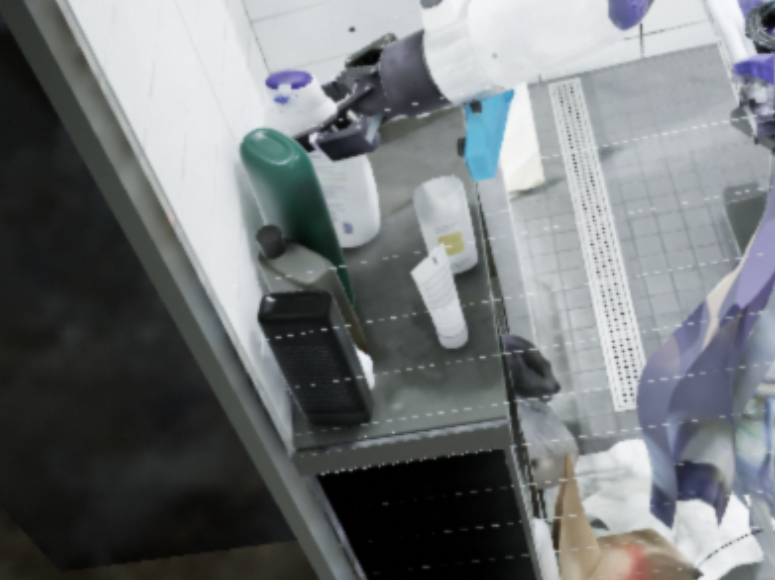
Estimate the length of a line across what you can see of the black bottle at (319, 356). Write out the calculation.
Physical span ≈ 7.3 cm
Edge pixels: (281, 373), (352, 343)
Span in pixels = √((352 − 281)² + (373 − 343)²) = 77 px
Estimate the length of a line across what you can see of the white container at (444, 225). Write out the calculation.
Physical span ≈ 5.0 cm
Edge pixels: (422, 232), (471, 219)
Span in pixels = √((471 − 422)² + (232 − 219)²) = 51 px
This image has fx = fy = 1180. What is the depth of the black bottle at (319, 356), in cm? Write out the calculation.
Depth = focal length × physical span / span in pixels = 1180 × 7.3 / 77 = 111.9 cm
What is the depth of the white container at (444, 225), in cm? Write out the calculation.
Depth = focal length × physical span / span in pixels = 1180 × 5.0 / 51 = 115.7 cm
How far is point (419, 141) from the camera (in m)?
1.369
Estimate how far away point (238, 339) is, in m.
1.020
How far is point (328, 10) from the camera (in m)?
1.288
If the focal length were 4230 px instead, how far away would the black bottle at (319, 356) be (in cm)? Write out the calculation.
Depth = focal length × physical span / span in pixels = 4230 × 7.3 / 77 = 401.0 cm
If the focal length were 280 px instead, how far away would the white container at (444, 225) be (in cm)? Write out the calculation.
Depth = focal length × physical span / span in pixels = 280 × 5.0 / 51 = 27.5 cm
